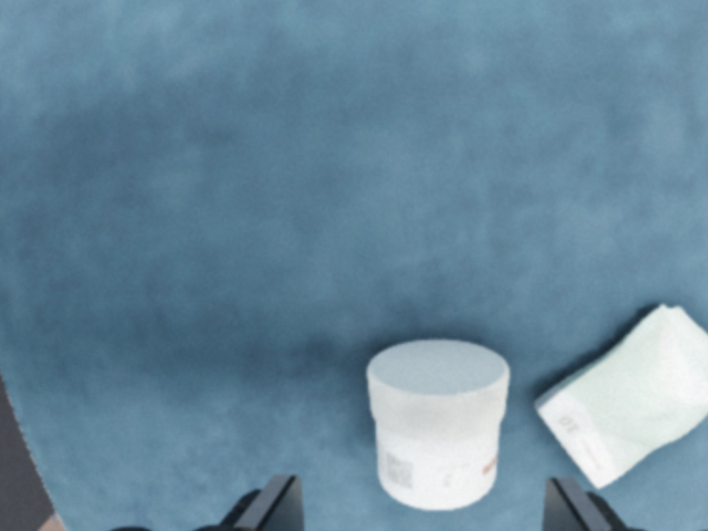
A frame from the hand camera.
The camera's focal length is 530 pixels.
Query: Which one is less deep in the scene, point (335, 165) or point (14, 342)?
(A) point (335, 165)
(B) point (14, 342)
Result: (A) point (335, 165)
Query: Work out how far point (335, 165) is from point (467, 212).
(A) 0.4 inches
(B) 1.2 inches
(C) 2.2 inches
(D) 0.7 inches
Result: (C) 2.2 inches
Query: Of point (97, 216) and point (548, 95), which has the smaller depth?
(A) point (97, 216)
(B) point (548, 95)
Result: (B) point (548, 95)
Query: distance from camera to point (410, 95)?
(A) 4.4 inches
(B) 8.0 inches
Result: (B) 8.0 inches
Query: From the camera, how far is point (467, 212)?
(A) 40.9 inches
(B) 24.0 inches
(C) 14.1 inches
(D) 8.3 inches
Result: (D) 8.3 inches
